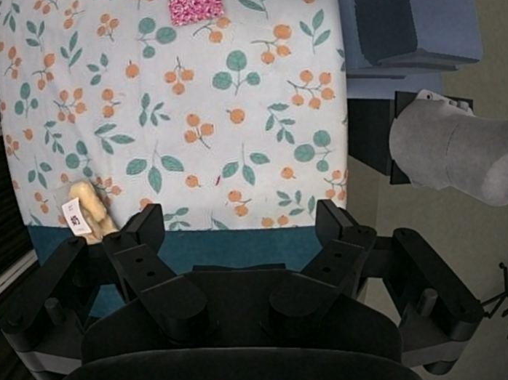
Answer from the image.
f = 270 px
The fingertips would come level with the spot at pixel [294, 184] after a forward move of 29 cm.
To center the spot at pixel [191, 51] on the tool axis, the gripper moves 8 cm to the left and 14 cm up.
Taken left-right from the claw, the spot at pixel [294, 184] is located 9 cm to the right.
To line up with the spot at pixel [160, 143], the gripper must shift left.
The forward distance from the fingertips along the gripper's axis to the spot at pixel [191, 51] is 29 cm.
The spot at pixel [160, 143] appears at a camera distance of 43 cm.
